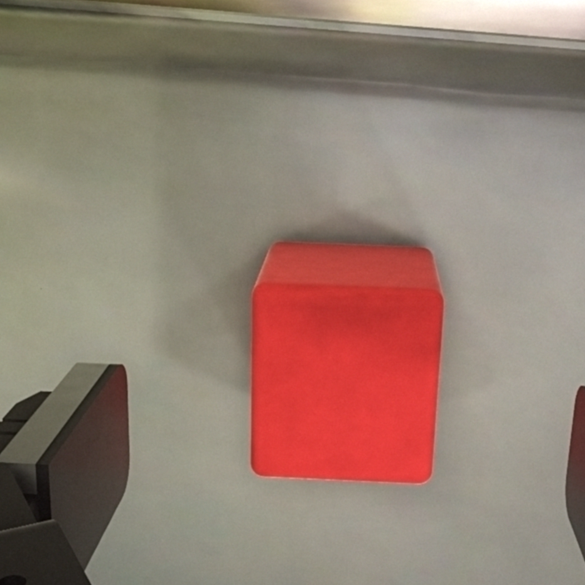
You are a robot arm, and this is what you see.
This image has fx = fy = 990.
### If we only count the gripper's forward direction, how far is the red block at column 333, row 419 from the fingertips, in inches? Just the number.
1.2

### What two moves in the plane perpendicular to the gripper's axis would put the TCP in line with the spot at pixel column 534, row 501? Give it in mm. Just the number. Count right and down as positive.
(43, 49)

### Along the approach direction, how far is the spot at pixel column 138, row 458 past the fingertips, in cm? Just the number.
6.8

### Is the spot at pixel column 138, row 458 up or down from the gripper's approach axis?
down

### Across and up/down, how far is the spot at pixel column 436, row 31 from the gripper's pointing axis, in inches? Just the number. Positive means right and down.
(0.6, -2.3)

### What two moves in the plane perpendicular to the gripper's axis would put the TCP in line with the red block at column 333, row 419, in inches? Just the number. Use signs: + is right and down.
(-0.1, 0.5)

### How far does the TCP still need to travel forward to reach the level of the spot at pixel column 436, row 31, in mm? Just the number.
51

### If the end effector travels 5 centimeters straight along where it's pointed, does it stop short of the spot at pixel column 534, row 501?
yes

